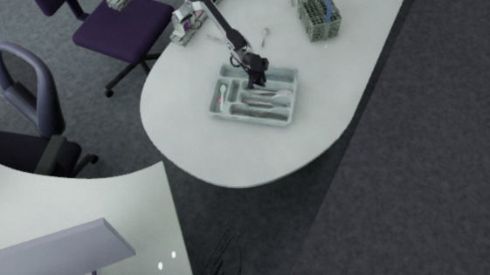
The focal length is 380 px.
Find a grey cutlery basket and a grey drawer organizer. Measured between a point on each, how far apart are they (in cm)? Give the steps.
Grey cutlery basket: at (318, 10), depth ≈ 181.0 cm
Grey drawer organizer: at (284, 82), depth ≈ 164.6 cm
Gap across the image ≈ 40.3 cm
Depth gap = 181.0 - 164.6 = 16.4 cm
Straight-line distance = √(gap across the image² + depth gap²) = √(40.3² + 16.4²) = 43.5 cm
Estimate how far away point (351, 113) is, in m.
1.628
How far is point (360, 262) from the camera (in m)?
2.020
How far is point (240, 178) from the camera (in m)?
1.493
